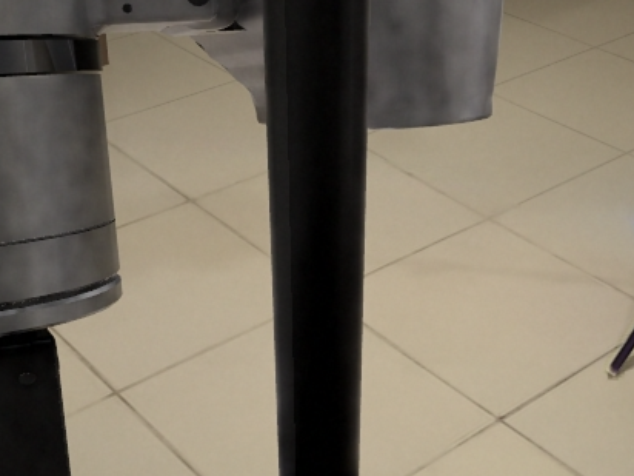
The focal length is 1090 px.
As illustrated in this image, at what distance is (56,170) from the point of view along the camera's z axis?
183 mm

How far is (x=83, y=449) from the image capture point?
1.529 metres

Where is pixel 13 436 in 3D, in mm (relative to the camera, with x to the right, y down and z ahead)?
(-52, 34, 187)

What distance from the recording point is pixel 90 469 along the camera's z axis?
1.495 metres

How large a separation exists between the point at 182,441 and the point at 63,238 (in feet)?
4.581

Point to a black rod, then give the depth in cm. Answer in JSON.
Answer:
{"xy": [313, 447], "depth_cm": 15.2}

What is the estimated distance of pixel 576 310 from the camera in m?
1.814

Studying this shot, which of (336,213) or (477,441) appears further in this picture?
(477,441)

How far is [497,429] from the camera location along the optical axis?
1.567 m

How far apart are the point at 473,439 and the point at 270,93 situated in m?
1.472

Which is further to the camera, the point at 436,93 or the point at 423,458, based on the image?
the point at 423,458

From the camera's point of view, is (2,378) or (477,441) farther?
(477,441)

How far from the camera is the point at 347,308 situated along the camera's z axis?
14.0 cm

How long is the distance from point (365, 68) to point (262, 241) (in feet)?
6.143

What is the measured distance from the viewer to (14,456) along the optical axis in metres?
0.188

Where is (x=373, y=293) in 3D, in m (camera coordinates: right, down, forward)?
(0.095, 0.094, 1.854)

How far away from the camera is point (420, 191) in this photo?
7.046 ft

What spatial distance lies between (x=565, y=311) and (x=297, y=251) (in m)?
1.730
